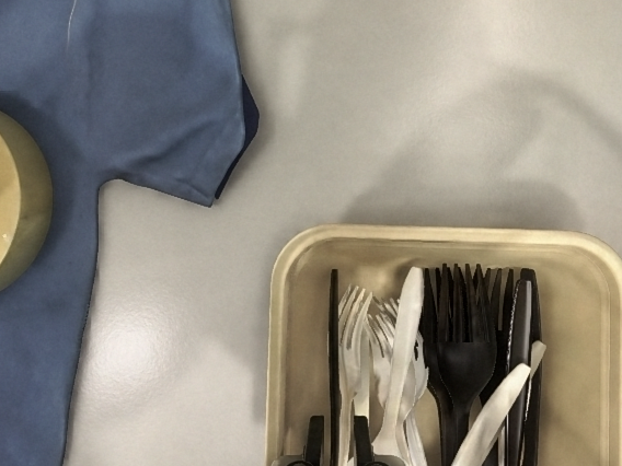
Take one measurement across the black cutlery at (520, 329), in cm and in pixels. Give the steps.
Real size ≈ 4.1 cm
Endpoints: (518, 365), (523, 280)
Apparent size = √((523 - 518)² + (365 - 280)²) = 85 px
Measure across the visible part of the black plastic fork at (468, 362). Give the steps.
Real size ≈ 2.7 cm
Endpoints: (438, 362), (496, 362)
Apparent size = 496 - 438 = 58 px
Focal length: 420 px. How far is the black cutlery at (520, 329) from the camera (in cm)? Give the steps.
Distance from the camera = focal length × real size / apparent size = 420 × 4.1 / 85 = 20.3 cm
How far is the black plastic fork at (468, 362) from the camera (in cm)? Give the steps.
Distance from the camera = focal length × real size / apparent size = 420 × 2.7 / 58 = 19.6 cm
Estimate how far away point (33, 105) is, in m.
0.230
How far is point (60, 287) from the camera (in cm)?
23.0
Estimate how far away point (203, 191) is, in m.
0.223
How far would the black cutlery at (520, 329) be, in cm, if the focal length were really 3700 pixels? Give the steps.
Distance from the camera = focal length × real size / apparent size = 3700 × 4.1 / 85 = 178.5 cm
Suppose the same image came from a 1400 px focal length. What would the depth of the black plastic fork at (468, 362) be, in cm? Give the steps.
Distance from the camera = focal length × real size / apparent size = 1400 × 2.7 / 58 = 65.2 cm
